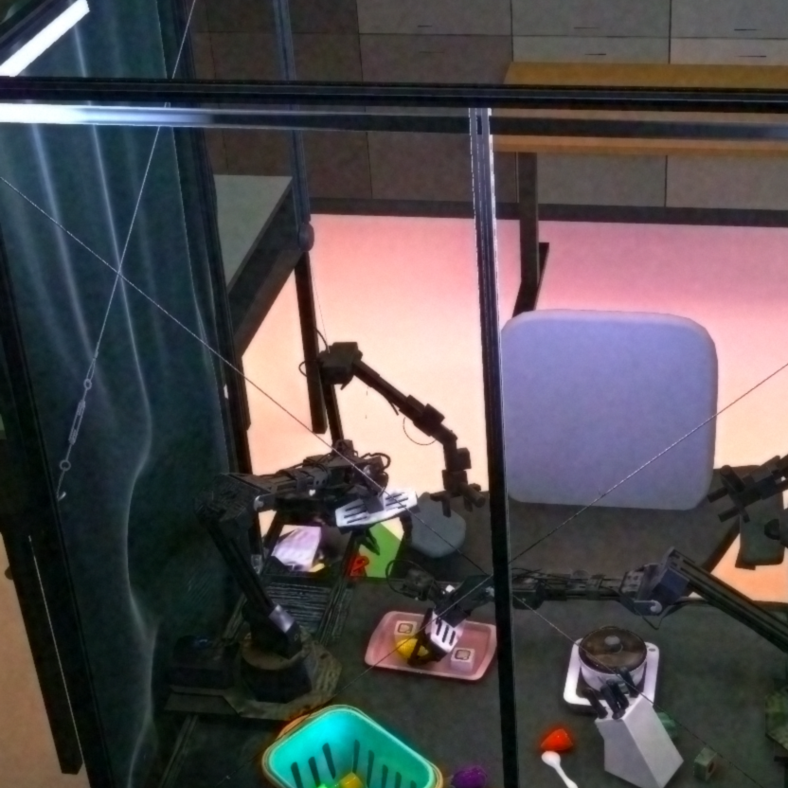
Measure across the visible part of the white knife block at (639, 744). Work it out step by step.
Real span ≈ 11.6 cm
Edges: (604, 765), (665, 729)
Apparent span = √((665 - 604)² + (765 - 729)²) = 71 px
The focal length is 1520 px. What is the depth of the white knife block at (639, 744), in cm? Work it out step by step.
Depth = focal length · real span / apparent span = 1520 · 11.6 / 71 = 248.3 cm
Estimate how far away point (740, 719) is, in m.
2.577
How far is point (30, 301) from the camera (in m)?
1.937
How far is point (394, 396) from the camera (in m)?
2.932
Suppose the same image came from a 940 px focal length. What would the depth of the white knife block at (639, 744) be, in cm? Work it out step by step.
Depth = focal length · real span / apparent span = 940 · 11.6 / 71 = 153.6 cm
